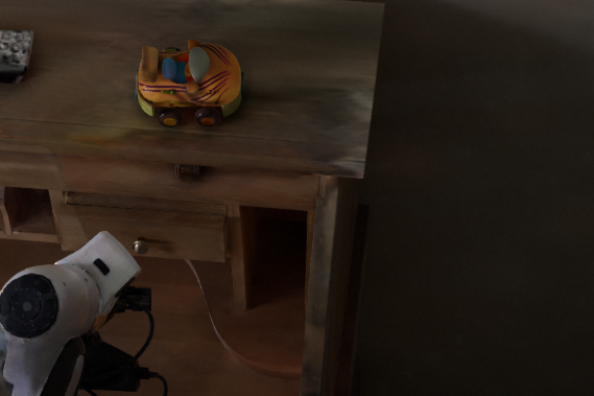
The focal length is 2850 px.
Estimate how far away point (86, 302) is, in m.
3.14
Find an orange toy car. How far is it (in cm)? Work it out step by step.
Pixel: (212, 77)
Endpoints: (135, 84), (244, 81)
Size in the image = √((244 - 135)² + (84 - 81)²) = 109 px
Actual size ≈ 12.4 cm
Distance = focal length · actual size / size in the image = 2850 · 12.4 / 109 = 324.2 cm
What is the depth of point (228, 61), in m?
3.26
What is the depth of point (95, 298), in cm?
318.0
